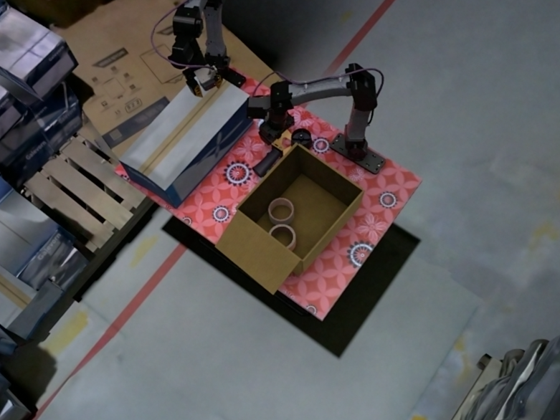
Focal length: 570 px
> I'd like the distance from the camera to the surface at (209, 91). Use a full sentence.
In camera coordinates, the surface at (209, 91) has a depth of 1.96 meters.
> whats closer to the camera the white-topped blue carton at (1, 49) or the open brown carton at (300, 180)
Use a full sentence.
Between the white-topped blue carton at (1, 49) and the open brown carton at (300, 180), the one closer to the camera is the open brown carton.
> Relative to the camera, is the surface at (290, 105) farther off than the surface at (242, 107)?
No.
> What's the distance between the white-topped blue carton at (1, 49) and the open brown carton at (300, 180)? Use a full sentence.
The distance from the white-topped blue carton at (1, 49) to the open brown carton at (300, 180) is 1.45 meters.
